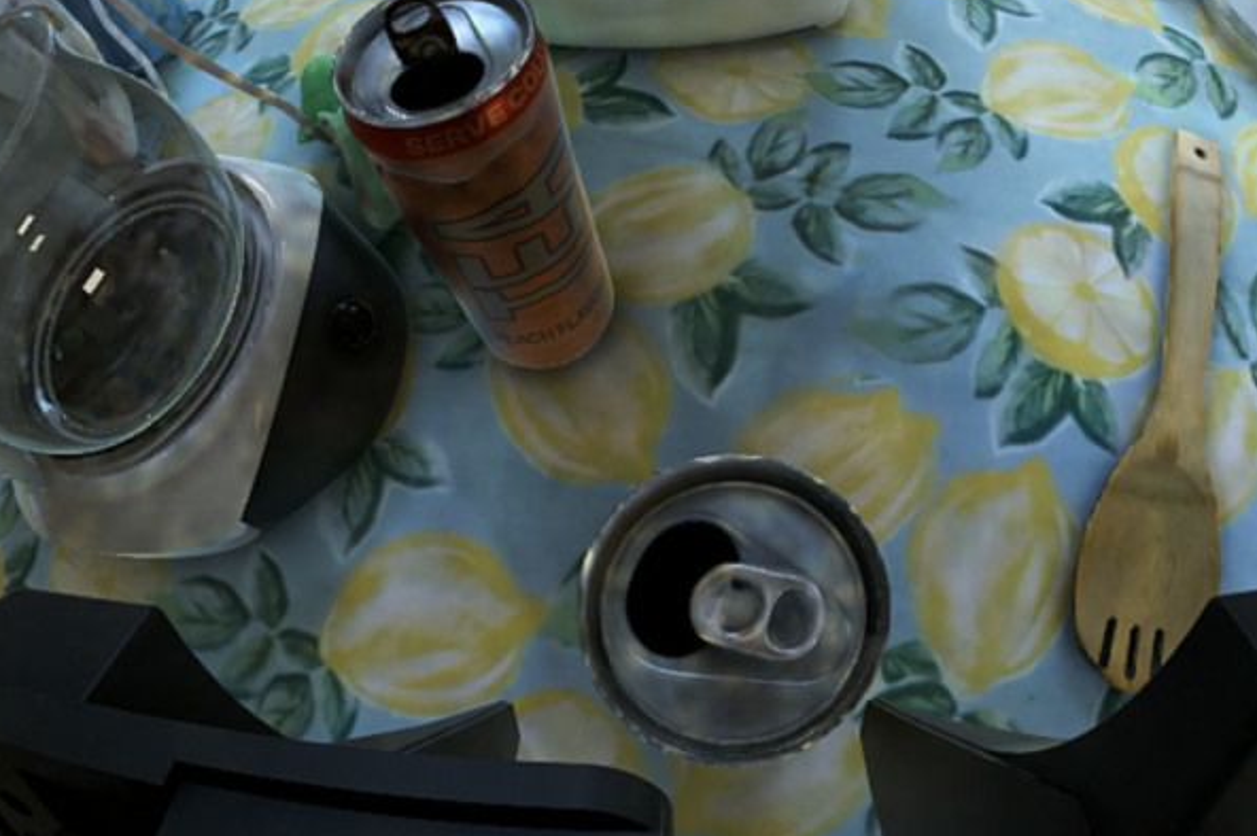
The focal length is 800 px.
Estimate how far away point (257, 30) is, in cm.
41.7
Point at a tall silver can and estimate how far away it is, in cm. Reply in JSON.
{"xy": [737, 639], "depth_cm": 12.9}
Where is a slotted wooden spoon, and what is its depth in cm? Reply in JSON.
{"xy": [1166, 499], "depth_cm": 27.3}
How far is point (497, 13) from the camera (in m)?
0.191
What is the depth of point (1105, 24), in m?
0.366
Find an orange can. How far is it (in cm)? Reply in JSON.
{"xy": [453, 111], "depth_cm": 17.4}
